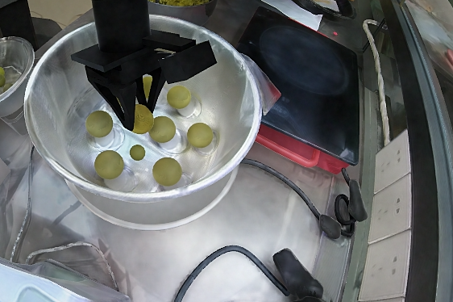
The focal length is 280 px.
**Question:** teleop here, will the olive-yellow ball seen at <199, 130> fit between the pads at 2 cm open? Return JSON.
**Answer:** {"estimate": false}

**Question:** Where along the depth axis is the olive-yellow ball seen at <199, 130>, counting from the camera in cm? Return JSON.
**Answer:** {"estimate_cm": 34.4}

